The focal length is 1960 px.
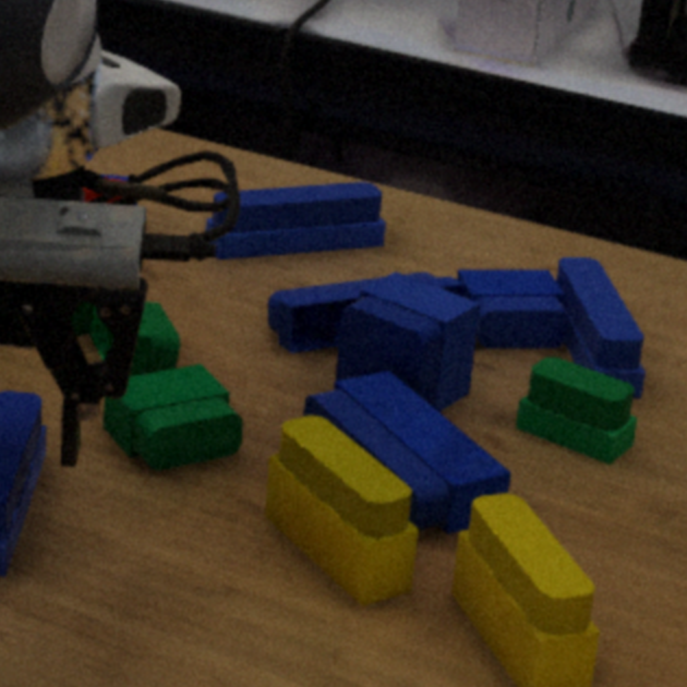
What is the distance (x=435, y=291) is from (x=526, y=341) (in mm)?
103

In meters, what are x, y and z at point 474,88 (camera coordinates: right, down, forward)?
(0.107, -0.207, 1.596)

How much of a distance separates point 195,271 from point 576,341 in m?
0.27

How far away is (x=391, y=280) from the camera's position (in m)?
1.22

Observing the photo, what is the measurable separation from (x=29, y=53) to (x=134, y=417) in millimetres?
362

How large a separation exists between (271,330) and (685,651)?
1.270ft

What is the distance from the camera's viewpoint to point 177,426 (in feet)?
3.62

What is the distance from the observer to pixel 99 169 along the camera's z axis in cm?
151.2

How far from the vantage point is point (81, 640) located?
0.97 metres

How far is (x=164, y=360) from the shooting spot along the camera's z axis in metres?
1.21

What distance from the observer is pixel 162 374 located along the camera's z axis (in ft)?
3.78

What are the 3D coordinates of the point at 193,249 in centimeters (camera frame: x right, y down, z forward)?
(-6.8, -4.2, 87.9)

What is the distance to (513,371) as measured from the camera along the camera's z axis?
1.26m

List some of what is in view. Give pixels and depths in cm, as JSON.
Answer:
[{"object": "green block", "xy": [177, 419], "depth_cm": 110.9}, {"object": "yellow block", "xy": [550, 635], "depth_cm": 94.2}]

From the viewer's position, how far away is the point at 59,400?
1.18m
